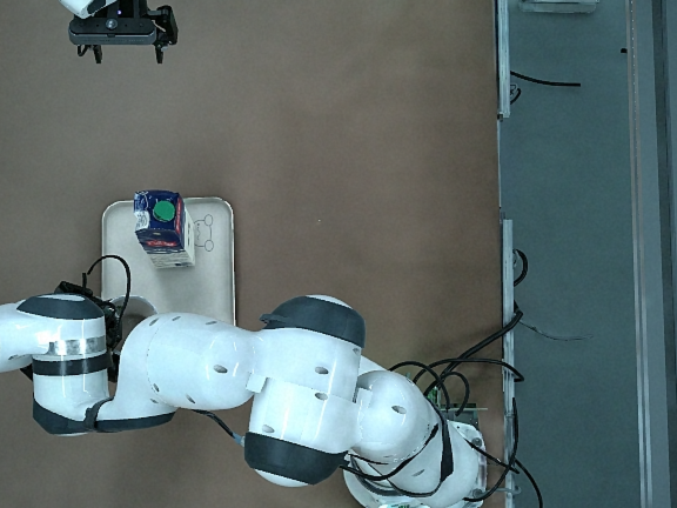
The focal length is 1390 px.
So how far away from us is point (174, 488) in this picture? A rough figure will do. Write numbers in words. Two hundred twenty-one centimetres.
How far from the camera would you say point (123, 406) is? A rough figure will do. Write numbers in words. One hundred sixty-five centimetres.
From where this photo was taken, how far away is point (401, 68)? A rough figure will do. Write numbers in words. Two hundred forty-four centimetres.
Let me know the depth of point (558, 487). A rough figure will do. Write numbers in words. Two hundred ninety-five centimetres.
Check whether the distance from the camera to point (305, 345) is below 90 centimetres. No.
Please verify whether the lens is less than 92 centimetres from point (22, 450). No.
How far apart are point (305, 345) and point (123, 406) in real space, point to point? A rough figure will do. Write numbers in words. Twenty-six centimetres.
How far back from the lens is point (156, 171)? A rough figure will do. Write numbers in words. Two hundred thirty-eight centimetres.
